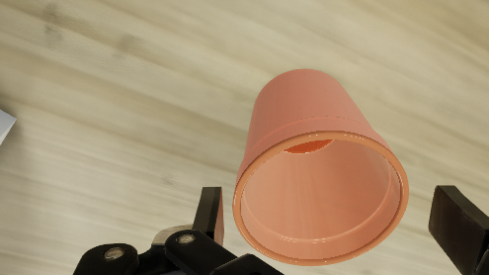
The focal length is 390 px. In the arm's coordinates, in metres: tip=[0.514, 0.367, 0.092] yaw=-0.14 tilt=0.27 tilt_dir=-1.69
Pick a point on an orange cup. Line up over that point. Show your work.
Orange cup: pixel (338, 194)
Where the gripper would land: (304, 112)
Error right in the picture ≈ 0.016 m
Error up in the picture ≈ -0.027 m
Picture right, in the arm's axes = (cos(yaw), sin(yaw)) = (cos(-0.14), sin(-0.14)) = (0.990, -0.140)
Picture up, in the arm's axes = (-sin(yaw), cos(yaw)) = (0.140, 0.990)
Move = error right × picture right + error up × picture up = 0.016 × (0.990, -0.140) + (-0.027) × (0.140, 0.990) = (0.012, -0.029) m
Goal = tip + move = (0.514, 0.367) + (0.012, -0.029) = (0.526, 0.338) m
Length of the move = √(0.012² + (-0.029)²) = 0.031 m
Lined up before moving (within 0.02 m)? 0.031 ≥ 0.02, so no
